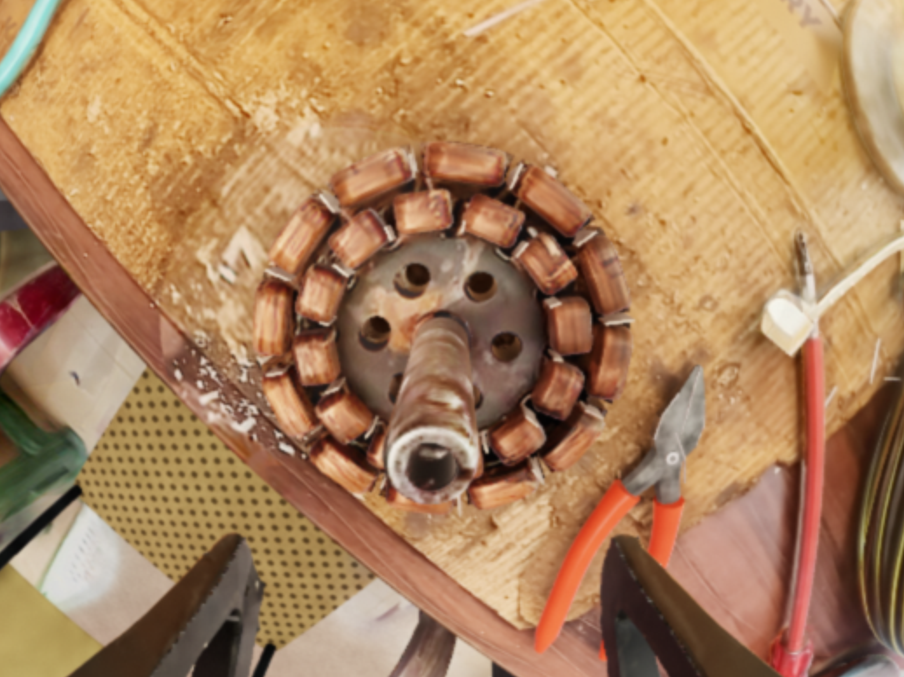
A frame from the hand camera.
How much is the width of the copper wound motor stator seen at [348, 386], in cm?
The width of the copper wound motor stator seen at [348, 386] is about 12.6 centimeters.

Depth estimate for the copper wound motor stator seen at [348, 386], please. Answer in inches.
From the lens, the copper wound motor stator seen at [348, 386] is about 7.1 inches away.

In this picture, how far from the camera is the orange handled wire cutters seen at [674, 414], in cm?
The orange handled wire cutters seen at [674, 414] is at a depth of 21.4 centimeters.

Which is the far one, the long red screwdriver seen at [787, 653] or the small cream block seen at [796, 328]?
Out of the long red screwdriver seen at [787, 653] and the small cream block seen at [796, 328], the one further from the camera is the long red screwdriver.

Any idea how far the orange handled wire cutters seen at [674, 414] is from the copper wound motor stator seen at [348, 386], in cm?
The estimated distance from the copper wound motor stator seen at [348, 386] to the orange handled wire cutters seen at [674, 414] is 14.0 centimeters.

